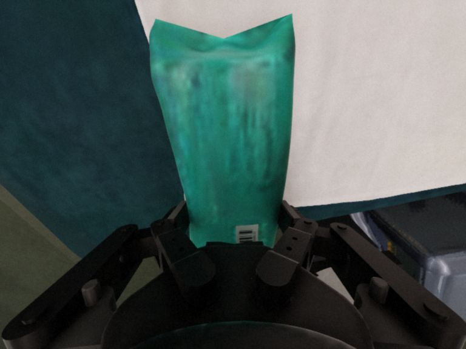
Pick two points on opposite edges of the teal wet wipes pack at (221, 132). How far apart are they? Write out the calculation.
Physical span: about 8.5 cm
Endpoints: (168, 135), (291, 130)
Span in pixels = sqrt((291 - 168)^2 + (135 - 130)^2) = 123 px
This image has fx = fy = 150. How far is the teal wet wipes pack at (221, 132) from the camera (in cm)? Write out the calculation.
Distance from the camera = focal length * physical span / span in pixels = 150 * 8.5 / 123 = 10.4 cm
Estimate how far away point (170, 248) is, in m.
0.070
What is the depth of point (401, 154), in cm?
17.7
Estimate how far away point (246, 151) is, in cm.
10.7
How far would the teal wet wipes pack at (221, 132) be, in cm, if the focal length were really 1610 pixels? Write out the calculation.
Distance from the camera = focal length * physical span / span in pixels = 1610 * 8.5 / 123 = 111.3 cm
